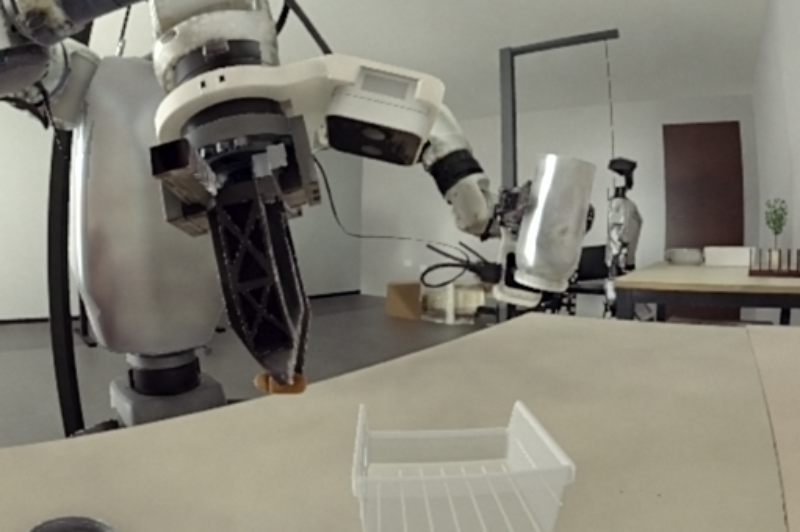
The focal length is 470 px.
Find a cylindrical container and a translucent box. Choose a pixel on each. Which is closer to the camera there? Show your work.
Cylindrical container: pixel (558, 241), depth ≈ 35.8 cm
Translucent box: pixel (403, 501), depth ≈ 17.1 cm
Comparison: 17.1 < 35.8
Closer to the camera: translucent box
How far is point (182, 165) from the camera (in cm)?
12.5
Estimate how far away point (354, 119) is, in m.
0.17
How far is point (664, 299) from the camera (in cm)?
130.2
